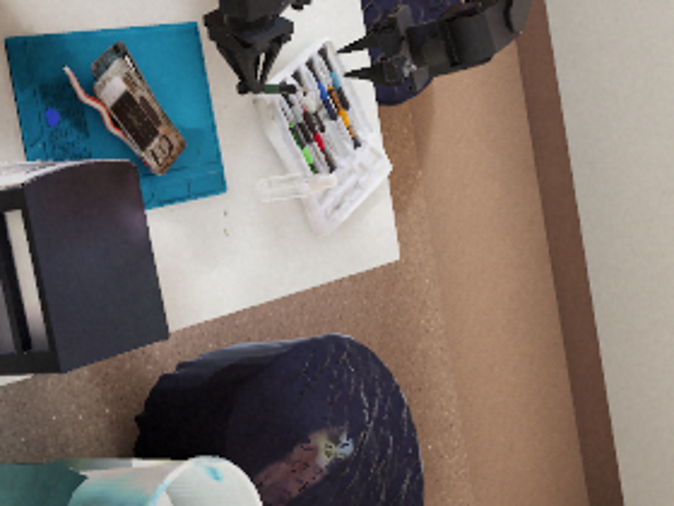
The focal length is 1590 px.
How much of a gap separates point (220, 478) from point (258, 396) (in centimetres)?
24.7

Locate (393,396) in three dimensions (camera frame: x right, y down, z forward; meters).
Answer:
(0.112, 0.283, 3.131)

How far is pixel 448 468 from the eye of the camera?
3680mm

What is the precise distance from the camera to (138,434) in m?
2.958

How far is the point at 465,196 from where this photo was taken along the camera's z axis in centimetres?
381.4

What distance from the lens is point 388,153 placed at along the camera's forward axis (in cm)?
359.5

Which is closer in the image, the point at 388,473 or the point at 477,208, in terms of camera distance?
the point at 388,473

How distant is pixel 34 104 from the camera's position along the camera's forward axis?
6.209 feet

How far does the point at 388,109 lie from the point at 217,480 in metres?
1.248

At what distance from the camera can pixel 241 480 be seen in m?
2.593

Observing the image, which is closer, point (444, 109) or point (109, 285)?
point (109, 285)

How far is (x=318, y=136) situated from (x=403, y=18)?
0.293 metres

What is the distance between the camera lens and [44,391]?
279.9 centimetres

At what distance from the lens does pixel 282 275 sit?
7.237 ft

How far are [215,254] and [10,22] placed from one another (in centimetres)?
42.0

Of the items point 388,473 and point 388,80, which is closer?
point 388,80

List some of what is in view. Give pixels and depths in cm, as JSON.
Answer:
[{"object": "white tool tray", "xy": [338, 206], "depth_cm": 228.2}]

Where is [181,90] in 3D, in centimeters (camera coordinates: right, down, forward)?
(-20.3, -21.2, 208.0)
